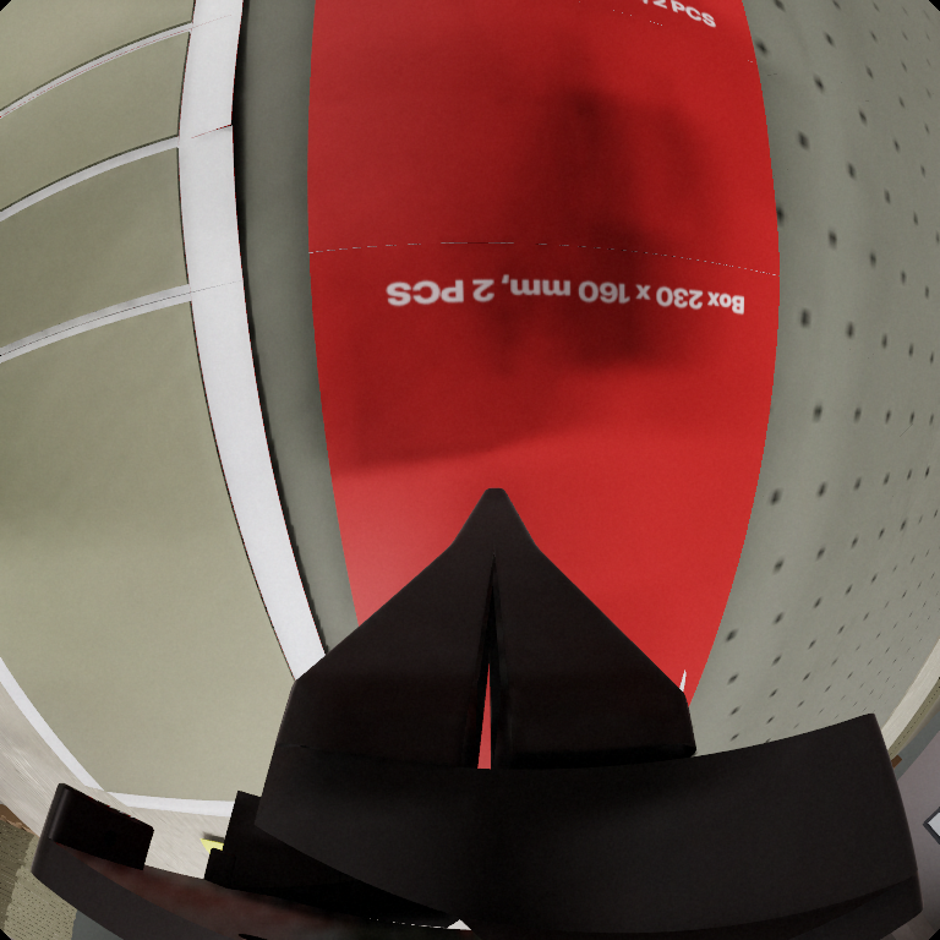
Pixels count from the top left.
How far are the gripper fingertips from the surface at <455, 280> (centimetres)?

6.0 cm

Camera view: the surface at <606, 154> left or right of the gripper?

right

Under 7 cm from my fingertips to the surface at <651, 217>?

no

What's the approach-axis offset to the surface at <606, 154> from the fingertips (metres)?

0.058 m

